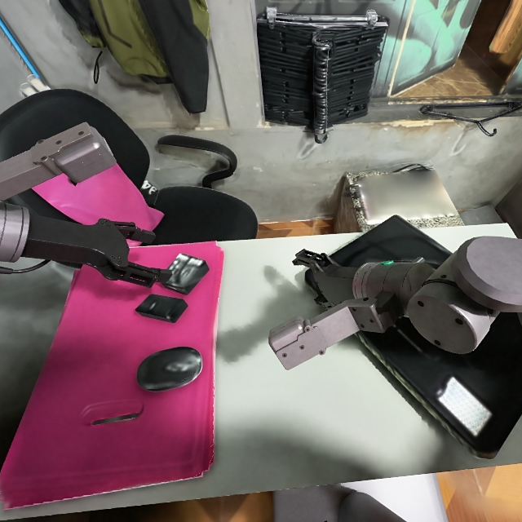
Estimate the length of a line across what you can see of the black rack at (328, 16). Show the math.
Physical size ≈ 33.9 cm
Edges: (266, 15), (380, 17)
Size in the image = √((380 - 266)² + (17 - 15)²) = 114 px
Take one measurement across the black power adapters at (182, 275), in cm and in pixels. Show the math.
Physical size ≈ 7.5 cm
Edges: (170, 290), (198, 257)
Size in the image = √((198 - 170)² + (290 - 257)²) = 43 px
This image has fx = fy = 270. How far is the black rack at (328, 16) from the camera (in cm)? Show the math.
Depth = focal length × physical size / size in the image = 270 × 33.9 / 114 = 80.3 cm
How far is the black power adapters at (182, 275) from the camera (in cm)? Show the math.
Depth = focal length × physical size / size in the image = 270 × 7.5 / 43 = 47.1 cm
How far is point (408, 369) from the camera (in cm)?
39.5
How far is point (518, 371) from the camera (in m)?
0.39
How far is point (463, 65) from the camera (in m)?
1.31
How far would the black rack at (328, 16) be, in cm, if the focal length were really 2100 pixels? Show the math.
Depth = focal length × physical size / size in the image = 2100 × 33.9 / 114 = 624.5 cm
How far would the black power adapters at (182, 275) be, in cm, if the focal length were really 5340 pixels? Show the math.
Depth = focal length × physical size / size in the image = 5340 × 7.5 / 43 = 931.4 cm
